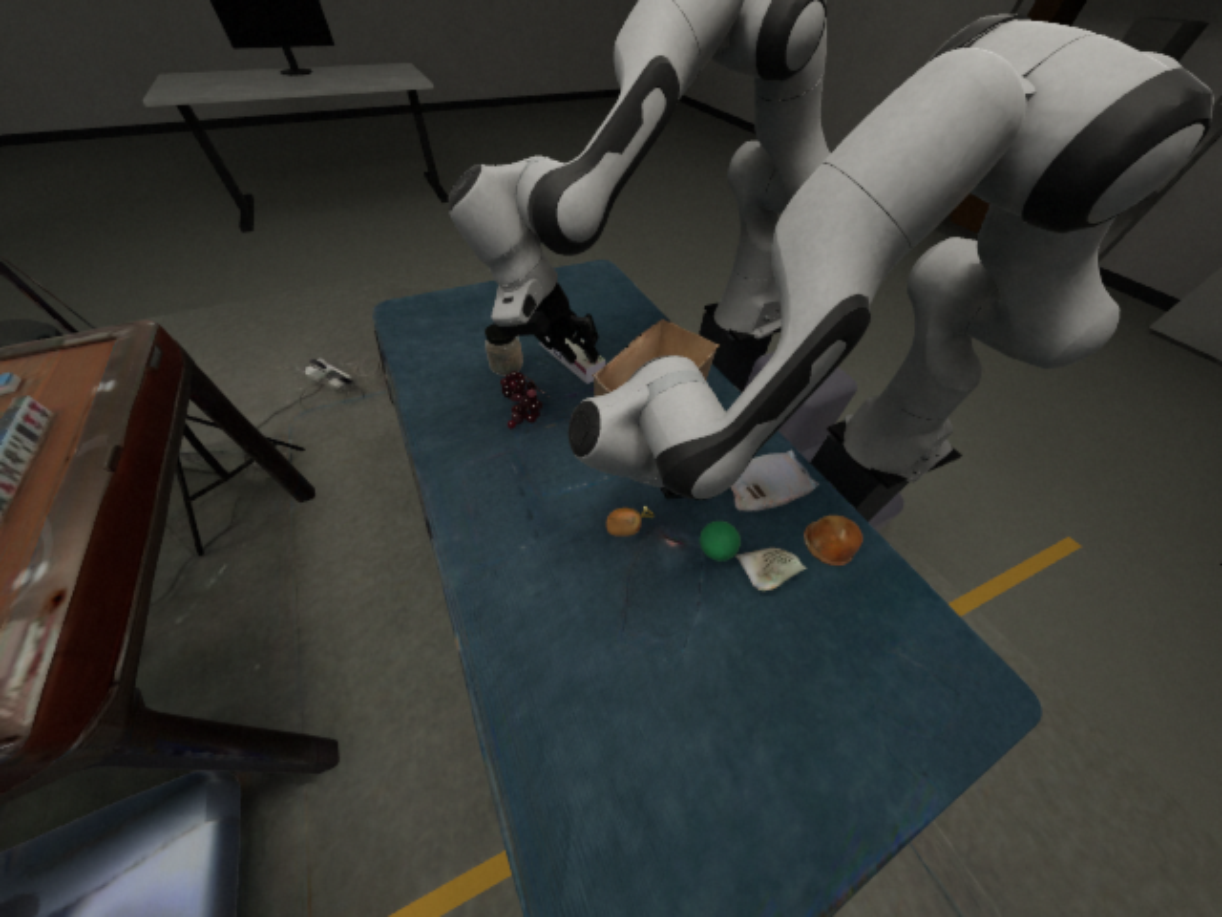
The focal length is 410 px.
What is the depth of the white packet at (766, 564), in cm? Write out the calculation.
Actual span ≈ 8.0 cm
Edge pixels: (748, 575), (789, 552)
Span in the image = √((789 − 748)² + (575 − 552)²) = 47 px
Distance = focal length × actual span ÷ span in the image = 410 × 8.0 ÷ 47 = 69.8 cm
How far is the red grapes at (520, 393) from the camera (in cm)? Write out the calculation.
Actual span ≈ 10.5 cm
Edge pixels: (517, 372), (525, 418)
Span in the image = √((525 − 517)² + (418 − 372)²) = 47 px
Distance = focal length × actual span ÷ span in the image = 410 × 10.5 ÷ 47 = 91.6 cm
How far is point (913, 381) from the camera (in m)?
0.700
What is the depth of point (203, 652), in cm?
126.4
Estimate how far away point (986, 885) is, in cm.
100.3
